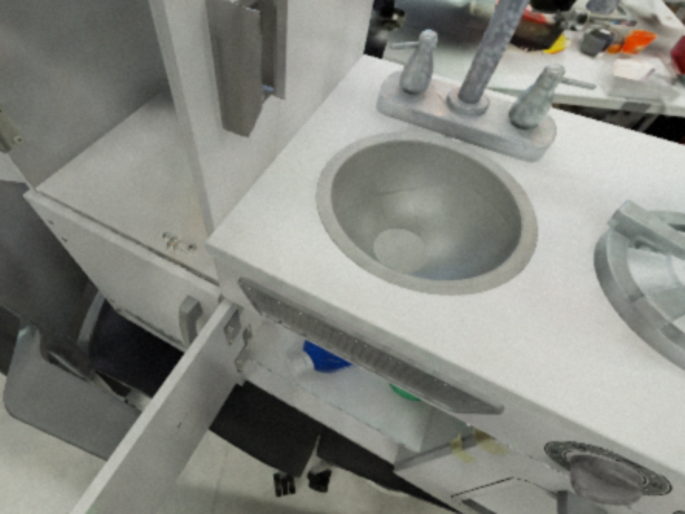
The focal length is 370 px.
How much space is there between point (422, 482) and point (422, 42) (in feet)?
1.632

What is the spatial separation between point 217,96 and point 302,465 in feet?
1.906

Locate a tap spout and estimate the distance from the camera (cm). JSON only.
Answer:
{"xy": [501, 31], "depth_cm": 29.0}

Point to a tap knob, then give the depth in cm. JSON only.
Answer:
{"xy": [548, 81], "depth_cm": 30.6}

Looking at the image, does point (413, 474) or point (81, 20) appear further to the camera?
point (413, 474)

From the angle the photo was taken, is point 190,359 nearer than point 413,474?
Yes

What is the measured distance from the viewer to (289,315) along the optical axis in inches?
10.86

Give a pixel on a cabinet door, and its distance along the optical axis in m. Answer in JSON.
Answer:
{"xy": [153, 471], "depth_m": 0.310}

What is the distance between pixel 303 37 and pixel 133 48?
0.270 metres

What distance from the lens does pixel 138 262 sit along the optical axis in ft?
1.125

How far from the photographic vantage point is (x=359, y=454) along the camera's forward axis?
58.2 cm

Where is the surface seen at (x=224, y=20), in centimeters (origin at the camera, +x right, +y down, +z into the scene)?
(-5.3, -10.6, 15.7)

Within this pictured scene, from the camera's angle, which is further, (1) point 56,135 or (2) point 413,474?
(2) point 413,474

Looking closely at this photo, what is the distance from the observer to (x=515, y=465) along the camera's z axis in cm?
31.4

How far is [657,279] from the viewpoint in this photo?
0.266 metres

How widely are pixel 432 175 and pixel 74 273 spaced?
0.522 m

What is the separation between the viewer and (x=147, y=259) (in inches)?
12.97

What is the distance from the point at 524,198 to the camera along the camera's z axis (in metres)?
0.309

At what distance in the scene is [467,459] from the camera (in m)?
0.348

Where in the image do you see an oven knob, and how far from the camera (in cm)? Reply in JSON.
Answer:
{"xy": [585, 474], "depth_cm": 25.0}

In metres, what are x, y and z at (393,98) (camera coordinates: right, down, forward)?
(0.043, -0.144, 0.342)
